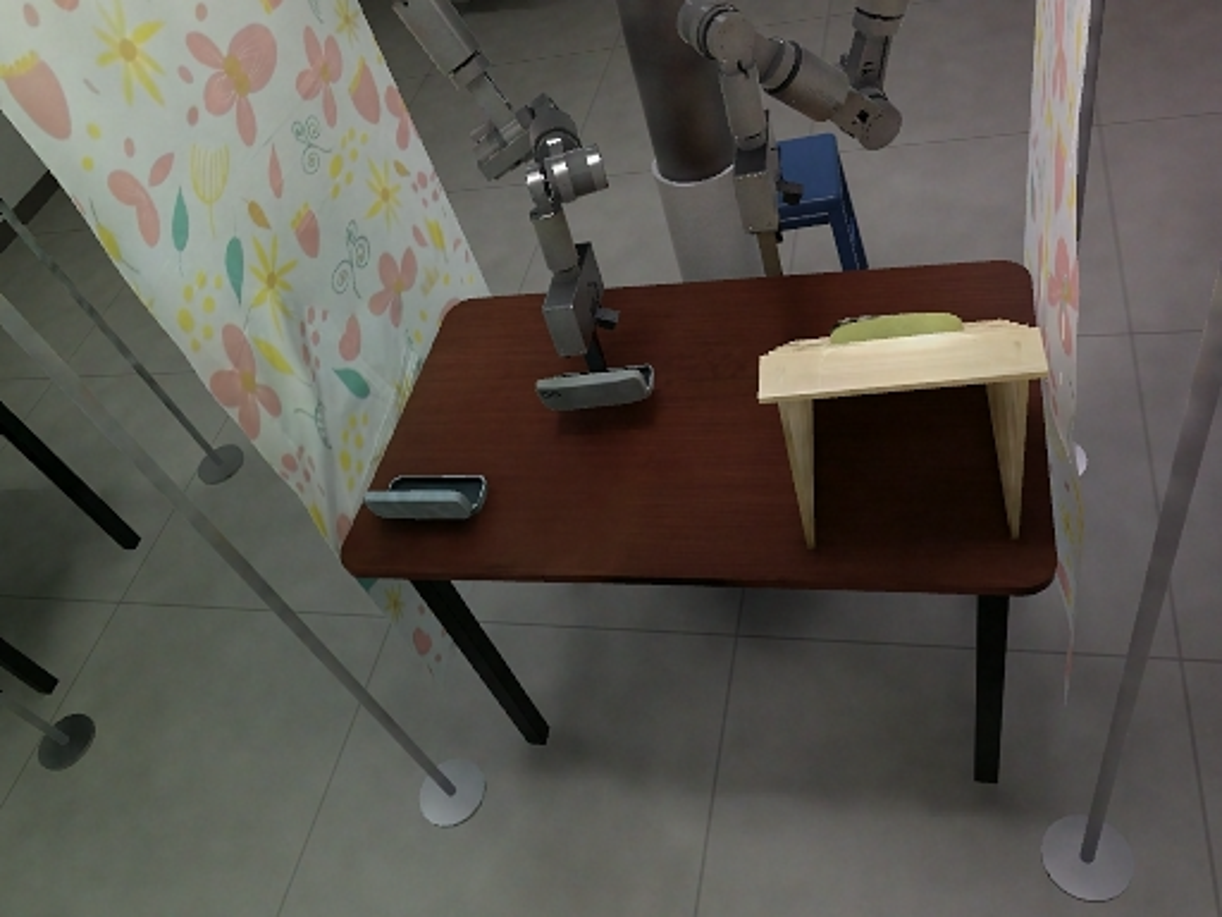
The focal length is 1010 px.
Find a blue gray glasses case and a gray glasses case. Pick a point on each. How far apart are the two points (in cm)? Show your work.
Blue gray glasses case: pixel (449, 495), depth ≈ 144.0 cm
Gray glasses case: pixel (621, 385), depth ≈ 145.0 cm
Gap in the image plane ≈ 29.2 cm
Depth gap = 145.0 - 144.0 = 1.0 cm
Total distance = √(gap in the image plane² + depth gap²) = √(29.2² + 1.0²) = 29.2 cm
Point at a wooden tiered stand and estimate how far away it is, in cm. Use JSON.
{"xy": [1010, 354], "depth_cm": 105.6}
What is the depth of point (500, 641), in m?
2.258
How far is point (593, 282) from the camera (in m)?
1.455
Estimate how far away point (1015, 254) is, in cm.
262.4
